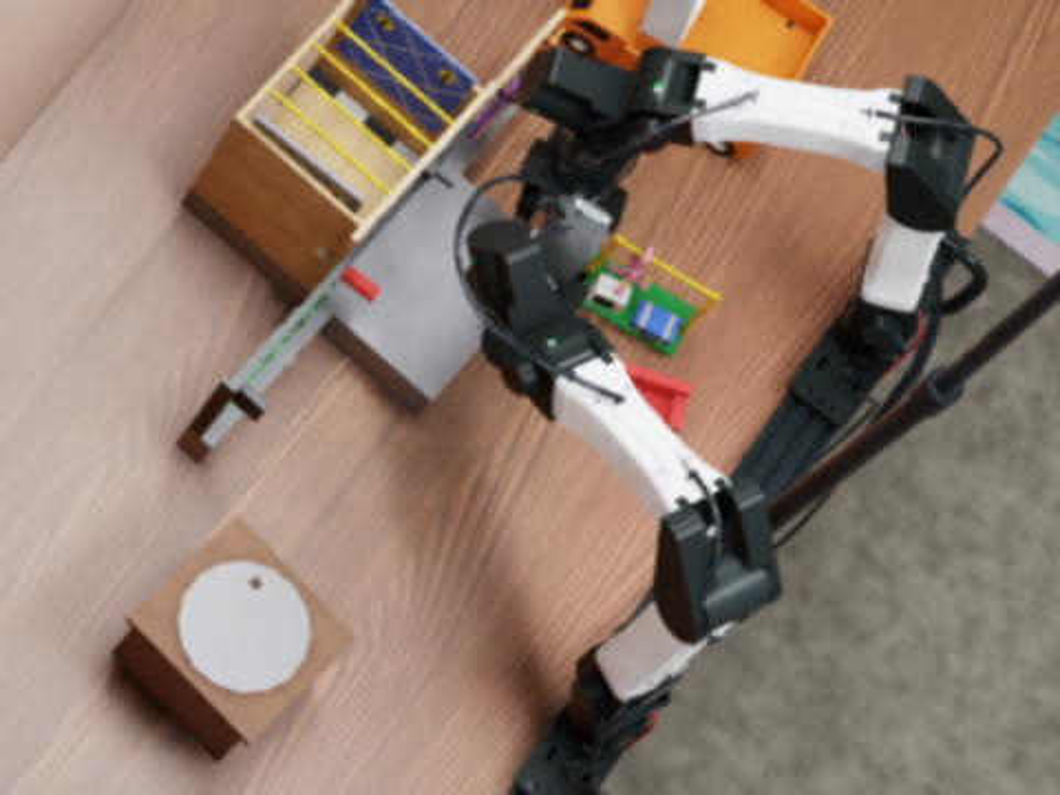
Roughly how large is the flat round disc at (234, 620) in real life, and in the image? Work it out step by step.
Actual span ≈ 12.0 cm
Endpoints: (191, 585), (295, 669)
Span in the image = √((295 - 191)² + (669 - 585)²) = 134 px
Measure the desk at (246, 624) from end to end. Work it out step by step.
Actual span ≈ 17.4 cm
Endpoints: (163, 705), (296, 576)
Span in the image = √((296 - 163)² + (705 - 576)²) = 185 px
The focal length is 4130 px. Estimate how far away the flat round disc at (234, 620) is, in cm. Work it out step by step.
Depth = focal length · actual span / span in the image = 4130 · 12.0 / 134 = 369.9 cm
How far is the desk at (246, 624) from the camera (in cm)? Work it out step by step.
Depth = focal length · actual span / span in the image = 4130 · 17.4 / 185 = 388.4 cm
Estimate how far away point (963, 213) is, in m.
4.155
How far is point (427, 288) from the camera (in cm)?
391.2
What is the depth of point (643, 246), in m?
4.048
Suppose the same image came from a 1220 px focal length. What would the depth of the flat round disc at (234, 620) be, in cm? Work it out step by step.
Depth = focal length · actual span / span in the image = 1220 · 12.0 / 134 = 109.3 cm
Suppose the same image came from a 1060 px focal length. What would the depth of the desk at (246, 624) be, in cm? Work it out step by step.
Depth = focal length · actual span / span in the image = 1060 · 17.4 / 185 = 99.7 cm
